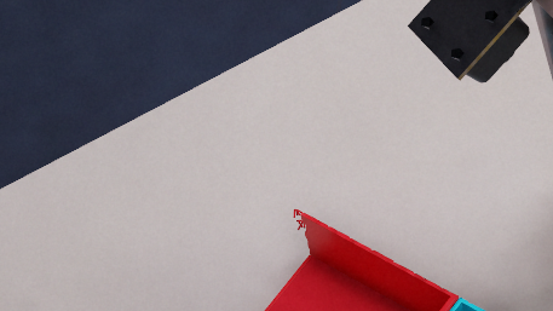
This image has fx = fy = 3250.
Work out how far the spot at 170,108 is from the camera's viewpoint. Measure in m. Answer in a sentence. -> The depth of the spot at 170,108 is 1.27m.
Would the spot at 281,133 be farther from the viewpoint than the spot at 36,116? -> Nope.
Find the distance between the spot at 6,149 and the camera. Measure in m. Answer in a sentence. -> From the lens, the spot at 6,149 is about 2.26m away.
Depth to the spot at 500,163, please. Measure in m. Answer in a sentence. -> Measured from the camera, the spot at 500,163 is 1.23m away.
